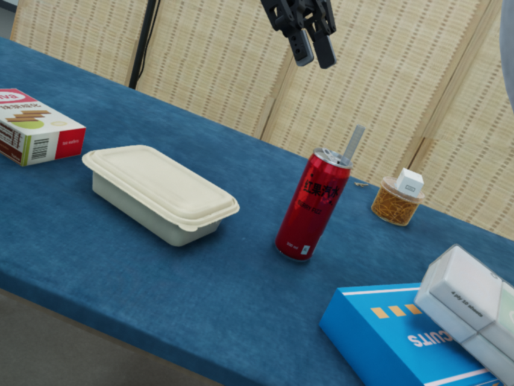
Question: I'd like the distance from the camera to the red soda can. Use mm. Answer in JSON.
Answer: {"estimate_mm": 592}

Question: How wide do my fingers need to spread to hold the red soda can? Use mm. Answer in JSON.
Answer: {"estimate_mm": 56}

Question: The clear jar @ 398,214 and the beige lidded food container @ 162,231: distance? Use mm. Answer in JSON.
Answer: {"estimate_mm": 493}

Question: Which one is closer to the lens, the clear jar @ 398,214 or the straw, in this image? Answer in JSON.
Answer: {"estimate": "straw"}

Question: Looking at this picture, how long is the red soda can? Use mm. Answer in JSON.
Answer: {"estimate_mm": 154}

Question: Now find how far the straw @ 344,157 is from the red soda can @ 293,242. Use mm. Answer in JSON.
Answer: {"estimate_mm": 129}

